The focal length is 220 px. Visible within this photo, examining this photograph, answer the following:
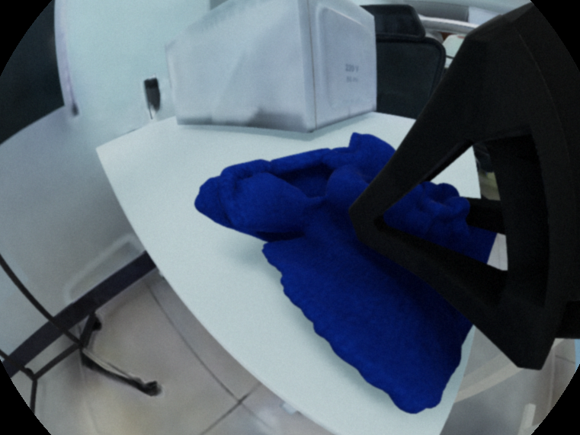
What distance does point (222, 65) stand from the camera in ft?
1.060

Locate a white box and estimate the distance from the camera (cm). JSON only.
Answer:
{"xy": [273, 48], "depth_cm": 24.9}

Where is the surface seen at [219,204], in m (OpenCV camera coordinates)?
(-0.031, -0.006, 0.094)

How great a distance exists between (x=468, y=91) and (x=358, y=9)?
1.572ft

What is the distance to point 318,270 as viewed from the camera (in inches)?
3.44

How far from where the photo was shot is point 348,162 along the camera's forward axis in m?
0.114

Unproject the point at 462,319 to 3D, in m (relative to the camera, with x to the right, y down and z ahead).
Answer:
(0.071, 0.042, 0.066)

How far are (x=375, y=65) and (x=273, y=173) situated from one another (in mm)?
483

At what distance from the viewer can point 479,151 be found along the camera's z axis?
3.403ft

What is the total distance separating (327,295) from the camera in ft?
0.240

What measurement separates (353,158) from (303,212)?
4.3cm

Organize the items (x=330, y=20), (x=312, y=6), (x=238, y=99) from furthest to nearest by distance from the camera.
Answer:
1. (x=238, y=99)
2. (x=330, y=20)
3. (x=312, y=6)

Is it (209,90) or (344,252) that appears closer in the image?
(344,252)

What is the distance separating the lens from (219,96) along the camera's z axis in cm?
36.9

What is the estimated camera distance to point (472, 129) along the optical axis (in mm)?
26

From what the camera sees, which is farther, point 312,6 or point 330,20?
point 330,20

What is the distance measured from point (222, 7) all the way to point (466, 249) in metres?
0.461

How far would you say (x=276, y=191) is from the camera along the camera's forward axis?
96 mm
